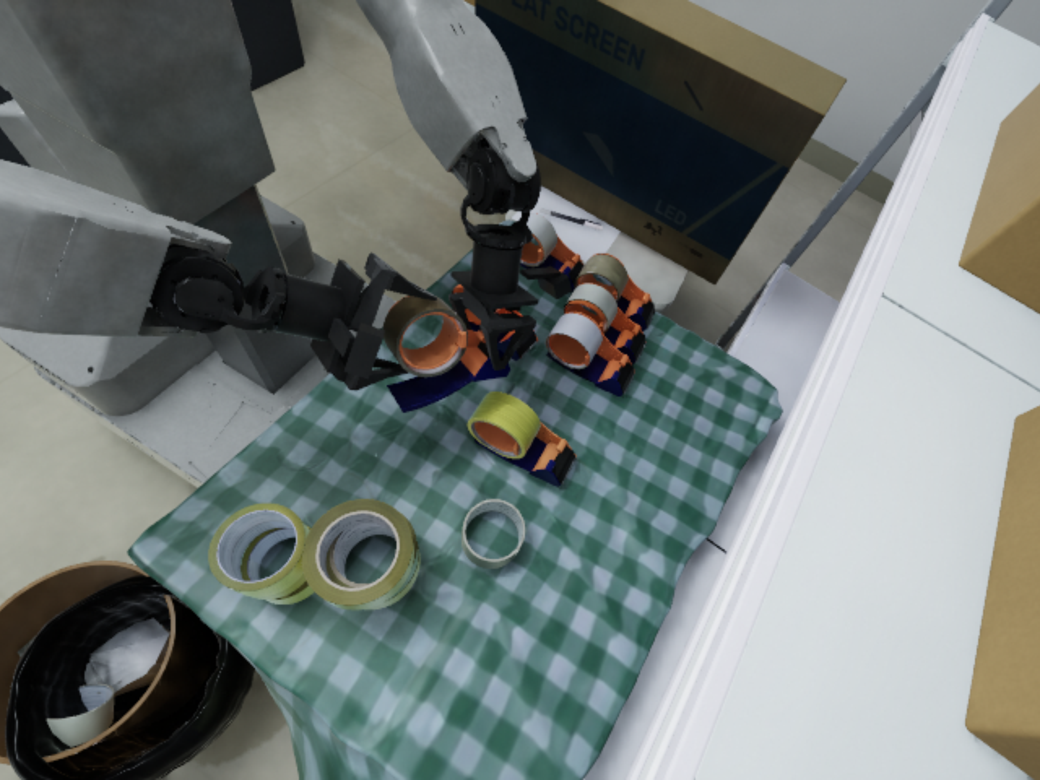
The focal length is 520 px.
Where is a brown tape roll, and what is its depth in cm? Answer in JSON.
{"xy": [420, 307], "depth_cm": 57.9}
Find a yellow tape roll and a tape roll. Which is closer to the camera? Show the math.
Yellow tape roll: pixel (514, 413), depth: about 72.0 cm
Tape roll: pixel (278, 512), depth: about 57.1 cm
Compare the depths: 57.1 < 72.0
Closer to the camera: tape roll
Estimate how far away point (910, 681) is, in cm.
26.9
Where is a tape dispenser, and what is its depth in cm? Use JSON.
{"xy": [463, 374], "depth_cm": 66.4}
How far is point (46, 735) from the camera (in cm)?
69.4
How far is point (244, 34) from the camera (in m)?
1.576
